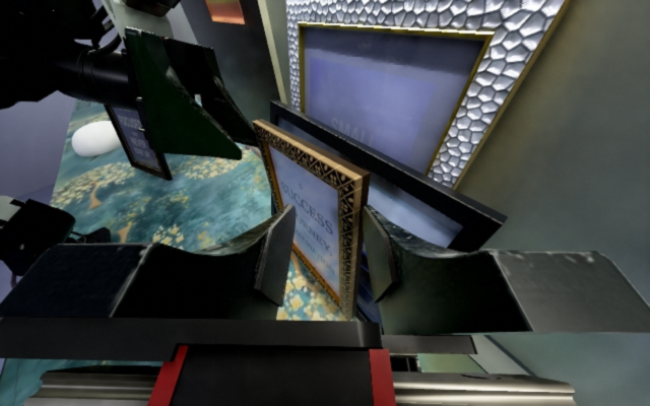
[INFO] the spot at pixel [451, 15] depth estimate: 12.0 centimetres
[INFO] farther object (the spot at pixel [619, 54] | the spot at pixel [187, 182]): the spot at pixel [187, 182]
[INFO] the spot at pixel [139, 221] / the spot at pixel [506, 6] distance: 67.7 centimetres
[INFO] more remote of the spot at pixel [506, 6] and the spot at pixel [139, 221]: the spot at pixel [139, 221]
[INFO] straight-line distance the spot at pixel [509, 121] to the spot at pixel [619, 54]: 4.7 centimetres
